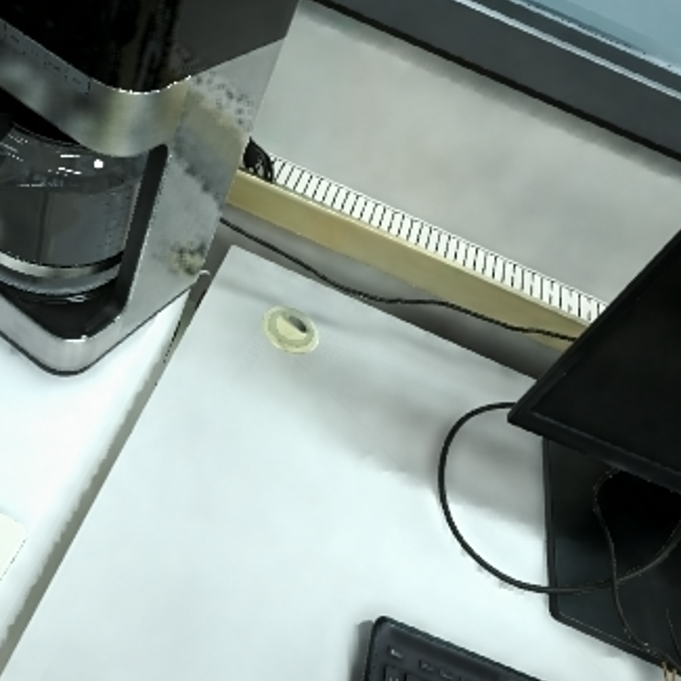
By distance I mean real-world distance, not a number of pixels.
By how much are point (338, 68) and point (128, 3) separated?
1.575 feet

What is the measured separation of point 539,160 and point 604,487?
40.6 cm

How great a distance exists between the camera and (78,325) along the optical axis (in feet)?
1.708

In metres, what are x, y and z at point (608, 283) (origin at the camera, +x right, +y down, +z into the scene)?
(0.332, -0.079, 0.908)

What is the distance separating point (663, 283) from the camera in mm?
530

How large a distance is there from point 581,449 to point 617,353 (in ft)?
0.388

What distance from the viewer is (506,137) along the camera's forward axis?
0.793 metres

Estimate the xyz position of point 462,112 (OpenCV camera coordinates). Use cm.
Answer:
(13.4, -26.7, 78.0)

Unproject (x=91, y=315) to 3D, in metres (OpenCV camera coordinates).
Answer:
(-0.206, -0.023, 0.532)

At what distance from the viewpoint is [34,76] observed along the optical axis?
36.7 centimetres

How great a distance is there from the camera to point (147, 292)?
0.559 m

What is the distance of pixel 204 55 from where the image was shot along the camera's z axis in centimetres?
39.0

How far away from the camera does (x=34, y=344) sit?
517mm

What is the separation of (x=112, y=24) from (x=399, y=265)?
57.1 cm

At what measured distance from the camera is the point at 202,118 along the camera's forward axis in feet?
1.449

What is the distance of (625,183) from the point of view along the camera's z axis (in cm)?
81.1
